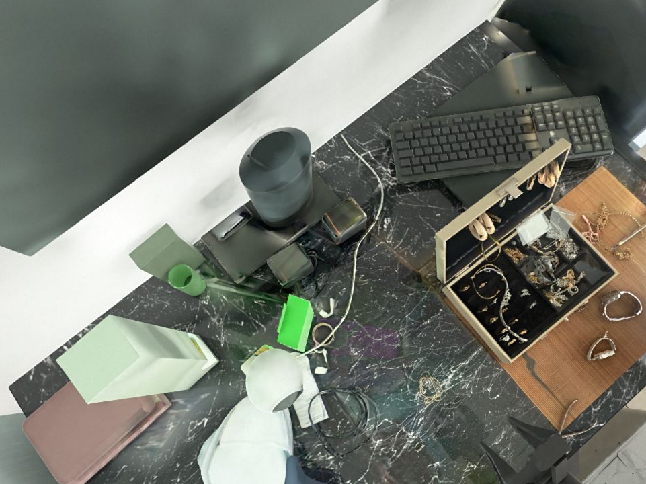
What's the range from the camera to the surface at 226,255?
Approx. 96 centimeters
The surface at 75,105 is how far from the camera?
Approx. 39 centimeters
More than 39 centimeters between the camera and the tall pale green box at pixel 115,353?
Yes
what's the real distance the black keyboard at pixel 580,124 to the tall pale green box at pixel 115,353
Approx. 95 centimeters
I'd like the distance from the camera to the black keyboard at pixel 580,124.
Approx. 98 centimeters
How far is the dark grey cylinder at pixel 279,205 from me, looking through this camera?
Approx. 85 centimeters
